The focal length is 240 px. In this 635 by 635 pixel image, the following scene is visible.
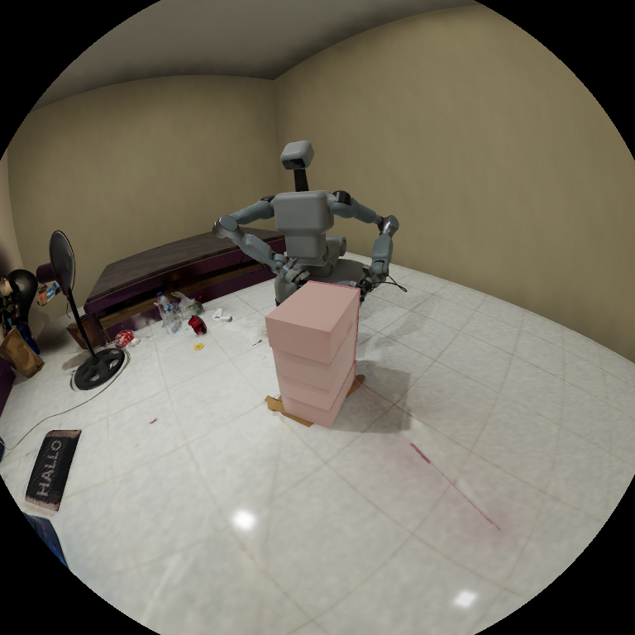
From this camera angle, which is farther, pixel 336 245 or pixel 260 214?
pixel 336 245

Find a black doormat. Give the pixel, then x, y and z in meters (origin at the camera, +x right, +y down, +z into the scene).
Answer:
(70, 439), at (-1.252, 0.619, 0.662)

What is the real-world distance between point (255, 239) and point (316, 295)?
1.908 feet

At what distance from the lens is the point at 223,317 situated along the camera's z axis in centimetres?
164.6

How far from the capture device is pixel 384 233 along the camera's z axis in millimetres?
1269

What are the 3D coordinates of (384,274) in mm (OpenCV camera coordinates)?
(329, -212, 1148)

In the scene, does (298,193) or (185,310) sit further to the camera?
(185,310)

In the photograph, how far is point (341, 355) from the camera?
0.790 meters

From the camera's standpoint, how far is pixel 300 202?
1143mm

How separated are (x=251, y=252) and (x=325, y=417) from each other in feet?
2.781

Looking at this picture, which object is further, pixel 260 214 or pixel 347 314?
pixel 260 214

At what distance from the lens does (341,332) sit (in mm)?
736

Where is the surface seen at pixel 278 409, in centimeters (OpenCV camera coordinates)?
(-16.3, 38.4, 95.8)

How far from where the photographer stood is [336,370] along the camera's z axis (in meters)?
0.756

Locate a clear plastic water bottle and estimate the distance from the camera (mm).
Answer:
[169,326], 1490 mm

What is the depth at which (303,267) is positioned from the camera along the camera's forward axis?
5.008 ft

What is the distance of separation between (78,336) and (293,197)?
191.0 cm

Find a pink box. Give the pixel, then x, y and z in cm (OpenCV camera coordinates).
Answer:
(295, 331), at (-6.1, 4.0, 67.4)

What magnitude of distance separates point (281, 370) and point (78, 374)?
152.9 cm

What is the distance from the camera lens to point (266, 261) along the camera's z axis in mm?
1226
